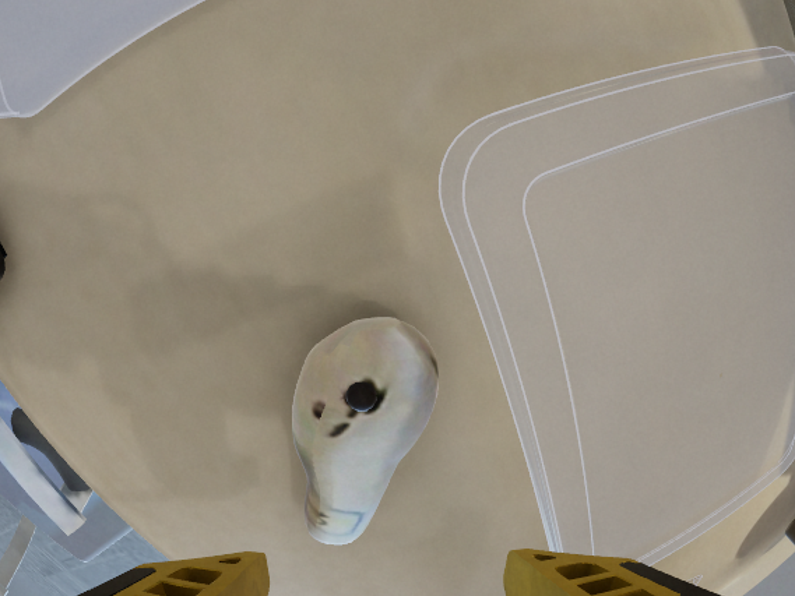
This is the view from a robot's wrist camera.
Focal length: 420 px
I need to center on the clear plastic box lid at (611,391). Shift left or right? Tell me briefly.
For the clear plastic box lid at (611,391), it's right.
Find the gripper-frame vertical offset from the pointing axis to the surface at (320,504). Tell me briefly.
Shift 0.03 metres down.
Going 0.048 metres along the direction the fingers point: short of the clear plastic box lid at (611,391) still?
yes
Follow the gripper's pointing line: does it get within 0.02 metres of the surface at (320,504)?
no
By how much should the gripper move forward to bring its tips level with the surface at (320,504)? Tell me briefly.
I'd say 0.08 metres.
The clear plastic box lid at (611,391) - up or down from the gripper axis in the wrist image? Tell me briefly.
Up, in the image.
